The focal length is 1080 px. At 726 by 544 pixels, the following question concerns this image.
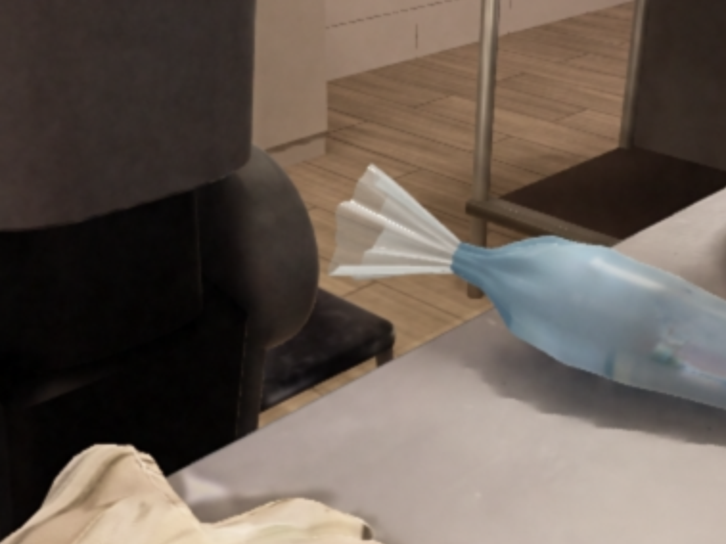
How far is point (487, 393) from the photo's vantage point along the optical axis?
53.1cm

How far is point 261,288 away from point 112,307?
0.10 meters

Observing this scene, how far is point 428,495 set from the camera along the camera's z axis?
45.8cm

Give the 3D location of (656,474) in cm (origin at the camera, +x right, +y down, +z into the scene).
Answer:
(12.9, 8.9, 47.1)

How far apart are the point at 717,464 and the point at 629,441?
40mm

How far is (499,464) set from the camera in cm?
47.7

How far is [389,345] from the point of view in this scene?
4.705ft

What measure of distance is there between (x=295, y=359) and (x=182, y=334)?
2.421ft

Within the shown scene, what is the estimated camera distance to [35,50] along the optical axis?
458 millimetres

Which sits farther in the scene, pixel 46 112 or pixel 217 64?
pixel 217 64

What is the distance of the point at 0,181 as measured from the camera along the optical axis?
1.577 feet

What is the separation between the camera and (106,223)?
550 mm

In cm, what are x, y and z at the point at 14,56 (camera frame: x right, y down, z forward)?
(-14.6, -9.0, 45.6)

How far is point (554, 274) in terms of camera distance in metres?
0.53

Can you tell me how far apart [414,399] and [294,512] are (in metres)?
0.13

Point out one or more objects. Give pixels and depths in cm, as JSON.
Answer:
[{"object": "light blue piping bag", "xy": [583, 288], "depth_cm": 51.5}]
